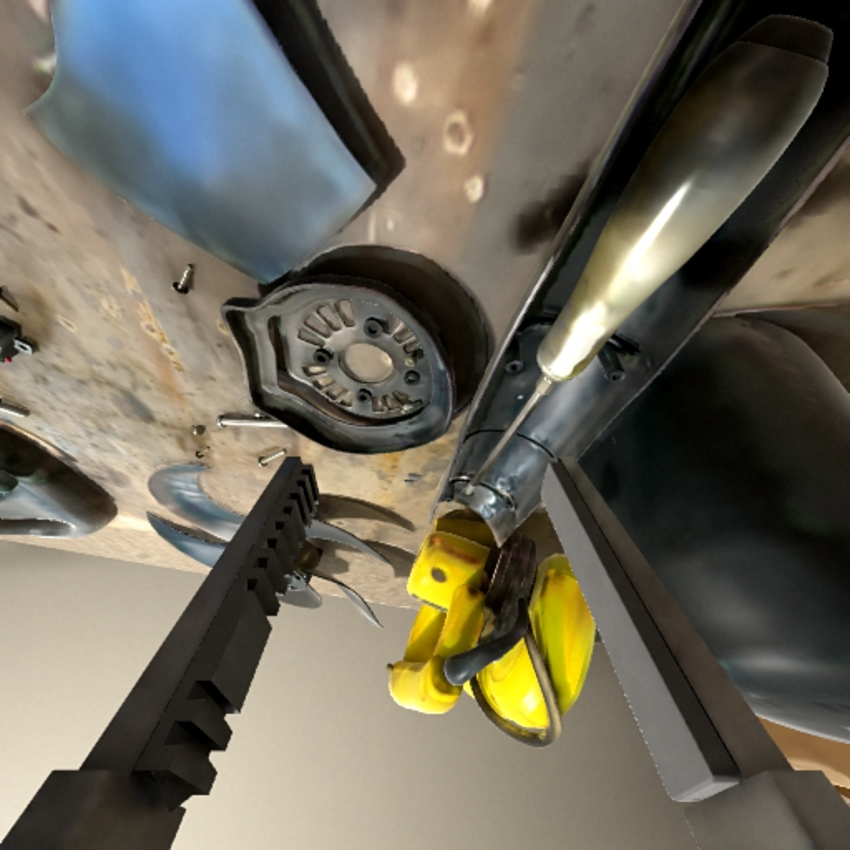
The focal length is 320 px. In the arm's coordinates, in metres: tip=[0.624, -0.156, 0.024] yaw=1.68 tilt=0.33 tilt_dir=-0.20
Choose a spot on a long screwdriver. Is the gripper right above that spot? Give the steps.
Long screwdriver: at (777, 88)
Spot straight below the gripper: (449, 286)
Gap right in the image ≈ 0.071 m
Gap up in the image ≈ 0.066 m
Image right, in the arm's axes = (cos(yaw), sin(yaw)) = (cos(1.68), sin(1.68)) = (-0.109, 0.994)
Image up, in the arm's axes = (-sin(yaw), cos(yaw)) = (-0.994, -0.109)
Move = gap right × image right + gap up × image up = 0.071 × (-0.109, 0.994) + 0.066 × (-0.994, -0.109) = (-0.073, 0.063) m
Goal = tip + move = (0.624, -0.156) + (-0.073, 0.063) = (0.551, -0.093) m
Length of the move = √((-0.073)² + 0.063²) = 0.096 m
Lined up (within 0.02 m)? 0.096 ≥ 0.02, so no
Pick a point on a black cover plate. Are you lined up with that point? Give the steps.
Black cover plate: at (293, 309)
Spot straight below the gripper: (449, 286)
Gap right in the image ≈ -0.075 m
Gap up in the image ≈ -0.010 m
Image right, in the arm's axes = (cos(yaw), sin(yaw)) = (cos(1.68), sin(1.68)) = (-0.109, 0.994)
Image up, in the arm's axes = (-sin(yaw), cos(yaw)) = (-0.994, -0.109)
Move = gap right × image right + gap up × image up = -0.075 × (-0.109, 0.994) + (-0.010) × (-0.994, -0.109) = (0.018, -0.073) m
Goal = tip + move = (0.624, -0.156) + (0.018, -0.073) = (0.642, -0.229) m
Length of the move = √(0.018² + (-0.073)²) = 0.075 m
Lined up (within 0.02 m)? 0.075 ≥ 0.02, so no
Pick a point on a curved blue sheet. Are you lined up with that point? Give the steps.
Curved blue sheet: at (143, 117)
Spot straight below the gripper: (449, 286)
Gap right in the image ≈ -0.098 m
Gap up in the image ≈ 0.058 m
Image right, in the arm's axes = (cos(yaw), sin(yaw)) = (cos(1.68), sin(1.68)) = (-0.109, 0.994)
Image up, in the arm's axes = (-sin(yaw), cos(yaw)) = (-0.994, -0.109)
Move = gap right × image right + gap up × image up = -0.098 × (-0.109, 0.994) + 0.058 × (-0.994, -0.109) = (-0.047, -0.104) m
Goal = tip + move = (0.624, -0.156) + (-0.047, -0.104) = (0.577, -0.260) m
Length of the move = √((-0.047)² + (-0.104)²) = 0.114 m
Lined up (within 0.02 m)? 0.114 ≥ 0.02, so no
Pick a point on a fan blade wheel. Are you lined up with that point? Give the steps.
Fan blade wheel: at (198, 510)
Spot straight below the gripper: (449, 286)
Gap right in the image ≈ -0.293 m
Gap up in the image ≈ -0.295 m
Image right, in the arm's axes = (cos(yaw), sin(yaw)) = (cos(1.68), sin(1.68)) = (-0.109, 0.994)
Image up, in the arm's axes = (-sin(yaw), cos(yaw)) = (-0.994, -0.109)
Move = gap right × image right + gap up × image up = -0.293 × (-0.109, 0.994) + (-0.295) × (-0.994, -0.109) = (0.325, -0.259) m
Goal = tip + move = (0.624, -0.156) + (0.325, -0.259) = (0.949, -0.415) m
Length of the move = √(0.325² + (-0.259)²) = 0.416 m
Lined up (within 0.02 m)? 0.416 ≥ 0.02, so no
